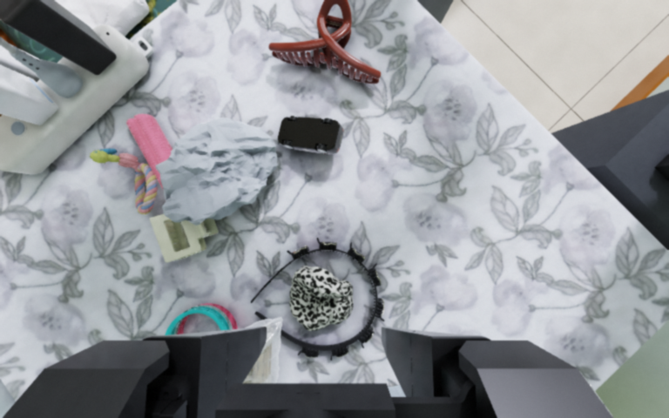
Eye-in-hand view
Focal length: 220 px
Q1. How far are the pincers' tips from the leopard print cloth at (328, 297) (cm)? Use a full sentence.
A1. Measured at the fingertips, my distance to the leopard print cloth at (328, 297) is 5.9 cm.

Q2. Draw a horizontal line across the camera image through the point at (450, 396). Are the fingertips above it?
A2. Yes.

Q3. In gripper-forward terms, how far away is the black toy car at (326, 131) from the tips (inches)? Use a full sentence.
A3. The approach depth from the fingertips to the black toy car at (326, 131) is about 1.7 in.

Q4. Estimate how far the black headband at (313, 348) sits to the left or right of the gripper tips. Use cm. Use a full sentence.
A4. Lining my fingers up with the black headband at (313, 348) takes a sideways move of 1.6 cm left.

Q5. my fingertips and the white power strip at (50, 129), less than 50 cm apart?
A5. Yes

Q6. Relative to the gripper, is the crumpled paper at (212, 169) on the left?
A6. Yes

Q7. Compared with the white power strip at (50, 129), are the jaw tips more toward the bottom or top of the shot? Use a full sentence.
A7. The jaw tips are nearer the bottom of the shot than the white power strip at (50, 129).

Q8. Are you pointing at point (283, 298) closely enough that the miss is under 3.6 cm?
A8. No

